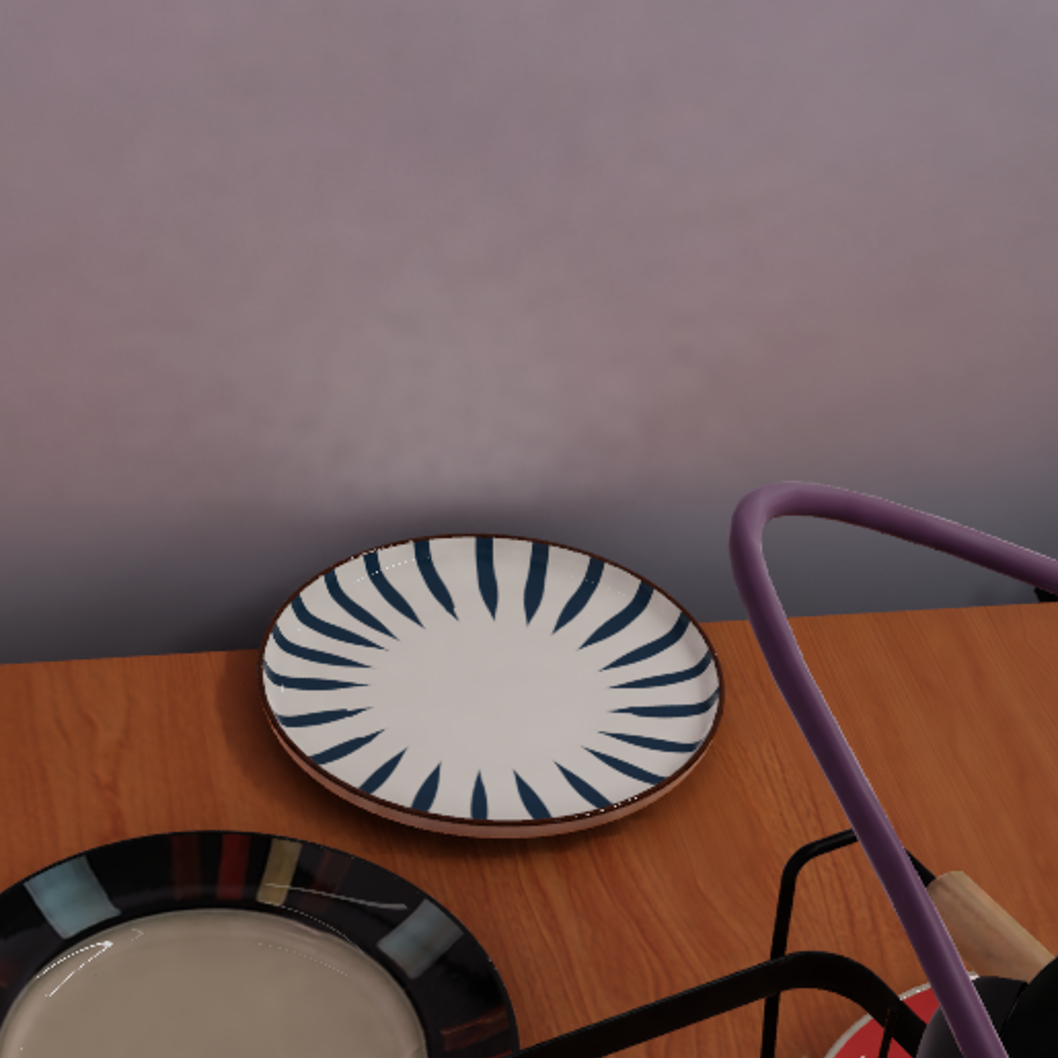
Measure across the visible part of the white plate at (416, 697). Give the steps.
Physical size ≈ 20.3 cm
Opposite edges: (259, 686), (724, 686)
Apparent size = 724 - 259 = 465 px
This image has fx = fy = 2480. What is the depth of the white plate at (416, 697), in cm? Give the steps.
Distance = focal length * physical size / apparent size = 2480 * 20.3 / 465 = 108.3 cm
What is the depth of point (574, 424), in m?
1.153
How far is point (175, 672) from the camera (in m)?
1.112
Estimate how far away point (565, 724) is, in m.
1.074
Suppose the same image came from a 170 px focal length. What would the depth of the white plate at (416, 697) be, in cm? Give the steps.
Distance = focal length * physical size / apparent size = 170 * 20.3 / 465 = 7.4 cm
